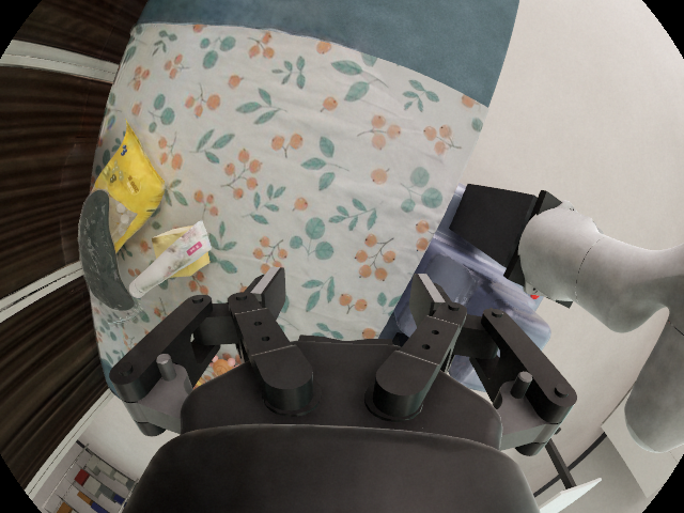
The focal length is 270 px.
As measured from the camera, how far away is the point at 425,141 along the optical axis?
37.0cm

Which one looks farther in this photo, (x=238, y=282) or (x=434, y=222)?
(x=238, y=282)

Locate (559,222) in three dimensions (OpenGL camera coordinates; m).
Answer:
(0.344, 0.053, -0.332)

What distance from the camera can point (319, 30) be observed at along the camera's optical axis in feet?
1.057

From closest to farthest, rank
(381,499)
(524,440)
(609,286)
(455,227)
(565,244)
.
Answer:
1. (381,499)
2. (524,440)
3. (609,286)
4. (565,244)
5. (455,227)

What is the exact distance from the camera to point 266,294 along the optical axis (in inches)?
4.63

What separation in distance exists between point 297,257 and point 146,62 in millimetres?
493

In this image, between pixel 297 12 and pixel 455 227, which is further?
pixel 455 227

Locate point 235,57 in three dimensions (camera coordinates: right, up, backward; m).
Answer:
(-0.173, 0.325, -0.337)

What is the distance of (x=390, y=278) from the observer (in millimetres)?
440

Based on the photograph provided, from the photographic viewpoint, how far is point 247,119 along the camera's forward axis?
371 millimetres

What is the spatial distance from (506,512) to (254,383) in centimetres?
6.3

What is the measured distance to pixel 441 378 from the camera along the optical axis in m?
0.067

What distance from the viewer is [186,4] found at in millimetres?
296

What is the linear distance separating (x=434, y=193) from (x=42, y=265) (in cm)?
90.3

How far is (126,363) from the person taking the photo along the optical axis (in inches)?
2.25

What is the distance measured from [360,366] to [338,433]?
0.049 metres
